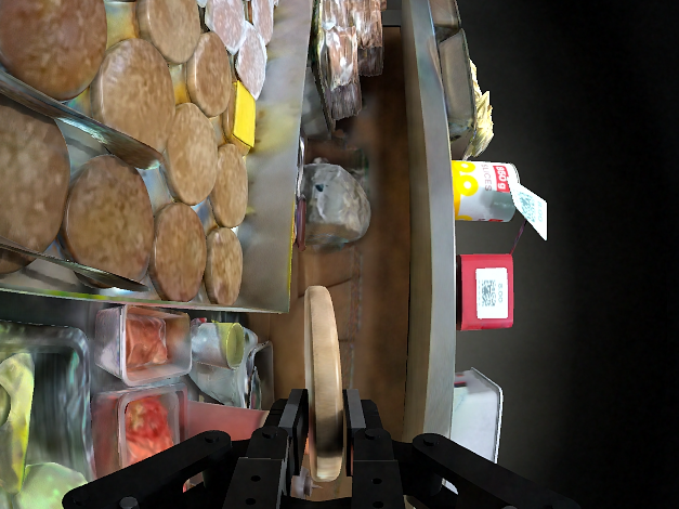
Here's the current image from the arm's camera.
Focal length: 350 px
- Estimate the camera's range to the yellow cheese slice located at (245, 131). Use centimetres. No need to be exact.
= 44
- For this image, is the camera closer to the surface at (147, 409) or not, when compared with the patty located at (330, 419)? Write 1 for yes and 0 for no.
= 0
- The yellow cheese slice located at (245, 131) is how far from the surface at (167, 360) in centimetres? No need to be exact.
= 36
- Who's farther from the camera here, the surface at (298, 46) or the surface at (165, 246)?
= surface at (298, 46)
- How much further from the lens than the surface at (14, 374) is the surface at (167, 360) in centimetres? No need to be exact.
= 28
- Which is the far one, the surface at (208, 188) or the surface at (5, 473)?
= surface at (208, 188)
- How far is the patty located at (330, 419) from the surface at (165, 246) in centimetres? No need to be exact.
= 22
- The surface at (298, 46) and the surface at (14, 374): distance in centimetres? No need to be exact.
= 59
